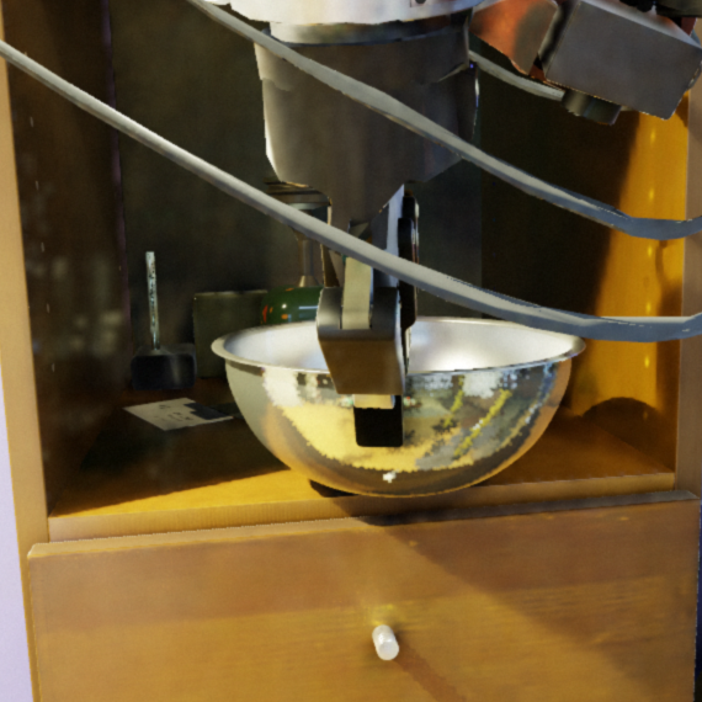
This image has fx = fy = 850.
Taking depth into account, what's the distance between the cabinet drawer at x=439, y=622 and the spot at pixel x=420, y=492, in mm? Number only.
83

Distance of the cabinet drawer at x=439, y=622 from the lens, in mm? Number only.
448

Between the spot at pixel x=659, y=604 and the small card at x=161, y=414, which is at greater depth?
small card at x=161, y=414

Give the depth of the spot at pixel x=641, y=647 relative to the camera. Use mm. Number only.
467

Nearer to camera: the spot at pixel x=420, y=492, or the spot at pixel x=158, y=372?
spot at pixel x=420, y=492

